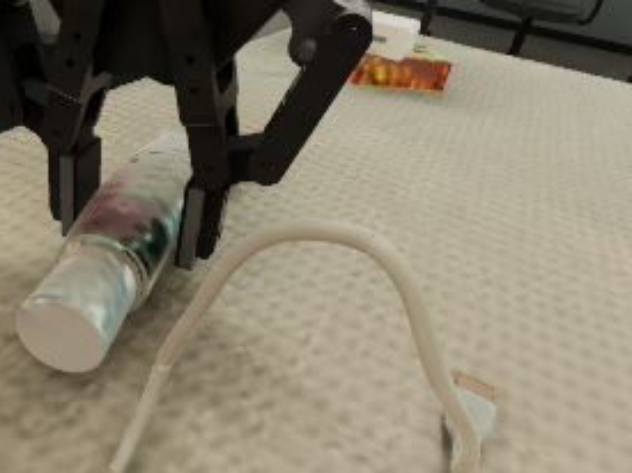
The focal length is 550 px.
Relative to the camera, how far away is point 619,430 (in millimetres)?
222

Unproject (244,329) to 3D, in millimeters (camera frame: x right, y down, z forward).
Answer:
(-30, 35, 211)

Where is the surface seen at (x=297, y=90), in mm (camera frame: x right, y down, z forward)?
(-8, -43, 165)

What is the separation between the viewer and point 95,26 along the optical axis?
0.15 meters

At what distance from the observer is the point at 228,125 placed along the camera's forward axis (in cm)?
19.2

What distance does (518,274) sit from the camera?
29.5cm

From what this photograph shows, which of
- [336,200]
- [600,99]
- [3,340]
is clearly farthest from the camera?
[600,99]

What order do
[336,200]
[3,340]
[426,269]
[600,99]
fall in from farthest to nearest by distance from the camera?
[600,99]
[336,200]
[426,269]
[3,340]

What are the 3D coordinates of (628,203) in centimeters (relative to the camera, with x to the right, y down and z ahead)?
(18.6, -2.2, 40.4)

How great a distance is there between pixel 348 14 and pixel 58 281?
0.356ft

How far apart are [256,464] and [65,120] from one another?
0.412 ft

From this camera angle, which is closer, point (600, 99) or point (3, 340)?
point (3, 340)

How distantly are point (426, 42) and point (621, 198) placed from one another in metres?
0.38

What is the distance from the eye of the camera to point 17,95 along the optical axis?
0.17 m

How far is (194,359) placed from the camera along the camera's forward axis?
19.1 centimetres

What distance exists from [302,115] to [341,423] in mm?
99

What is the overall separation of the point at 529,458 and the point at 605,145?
1.193 feet

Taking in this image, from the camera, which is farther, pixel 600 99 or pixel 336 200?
pixel 600 99

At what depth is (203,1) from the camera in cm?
14.8

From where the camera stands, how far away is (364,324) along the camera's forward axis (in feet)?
0.76

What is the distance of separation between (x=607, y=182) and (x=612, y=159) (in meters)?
0.05

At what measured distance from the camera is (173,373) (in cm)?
18.3
